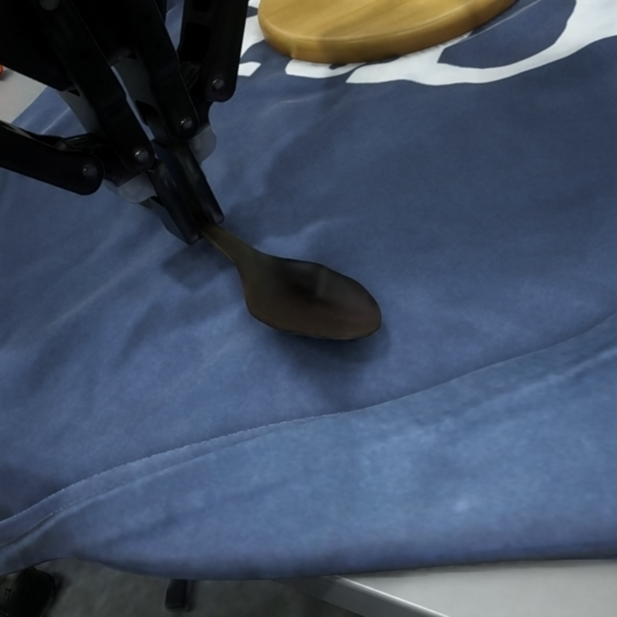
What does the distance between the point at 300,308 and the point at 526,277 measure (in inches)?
3.03

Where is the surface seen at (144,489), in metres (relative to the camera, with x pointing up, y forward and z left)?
(-0.053, 0.207, 0.048)

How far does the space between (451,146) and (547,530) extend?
18.3cm

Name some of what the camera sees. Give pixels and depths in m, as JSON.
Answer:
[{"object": "dark plastic spoon", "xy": [350, 306], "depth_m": 0.230}]

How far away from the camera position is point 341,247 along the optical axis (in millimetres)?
273

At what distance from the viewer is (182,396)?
0.24 meters

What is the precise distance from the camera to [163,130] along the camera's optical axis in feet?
0.83

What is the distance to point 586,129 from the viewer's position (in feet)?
0.93

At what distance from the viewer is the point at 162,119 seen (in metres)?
0.25

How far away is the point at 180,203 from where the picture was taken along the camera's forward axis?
0.26 metres

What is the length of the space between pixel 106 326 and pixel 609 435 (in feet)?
0.61

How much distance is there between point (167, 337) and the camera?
26.3 centimetres

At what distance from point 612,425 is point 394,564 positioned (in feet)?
0.21

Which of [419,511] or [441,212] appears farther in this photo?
[441,212]

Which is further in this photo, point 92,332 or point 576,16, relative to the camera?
point 576,16

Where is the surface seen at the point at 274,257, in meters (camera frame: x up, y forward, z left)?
(0.019, 0.259, 0.013)

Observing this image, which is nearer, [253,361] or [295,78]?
[253,361]

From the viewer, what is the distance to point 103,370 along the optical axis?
0.855 ft
